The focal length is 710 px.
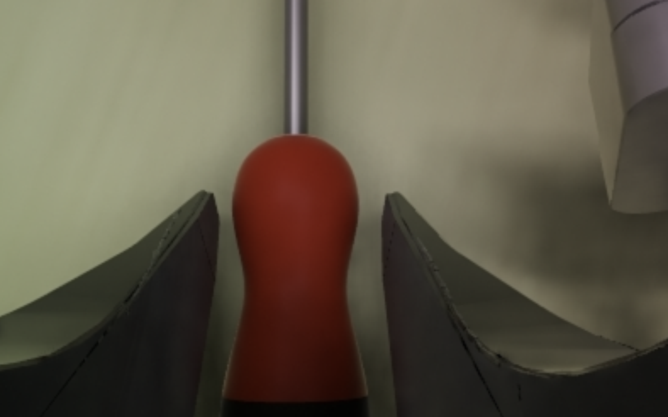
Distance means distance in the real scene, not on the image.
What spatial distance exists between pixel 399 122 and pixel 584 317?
6.1 centimetres

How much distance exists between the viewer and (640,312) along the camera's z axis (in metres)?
0.16

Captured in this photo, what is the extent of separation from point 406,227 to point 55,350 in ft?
0.22

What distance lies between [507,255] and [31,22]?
12.1 cm

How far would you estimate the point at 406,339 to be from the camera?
0.388 ft

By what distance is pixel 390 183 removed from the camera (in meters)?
0.16

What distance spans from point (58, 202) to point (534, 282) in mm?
109

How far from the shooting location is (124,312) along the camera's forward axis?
87 millimetres

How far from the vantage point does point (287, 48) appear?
0.15 metres

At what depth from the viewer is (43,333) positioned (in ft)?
0.25

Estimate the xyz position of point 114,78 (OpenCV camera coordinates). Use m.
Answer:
(-0.050, -0.030, 0.163)

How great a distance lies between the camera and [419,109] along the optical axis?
16.4 centimetres

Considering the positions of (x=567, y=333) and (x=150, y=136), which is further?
(x=150, y=136)

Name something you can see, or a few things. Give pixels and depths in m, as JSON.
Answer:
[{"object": "red black flathead screwdriver", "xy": [311, 205], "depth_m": 0.134}]

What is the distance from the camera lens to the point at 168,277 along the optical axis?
0.11m

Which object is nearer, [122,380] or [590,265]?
[122,380]

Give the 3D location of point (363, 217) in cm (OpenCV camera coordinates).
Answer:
(0.7, 0.2, 16.1)
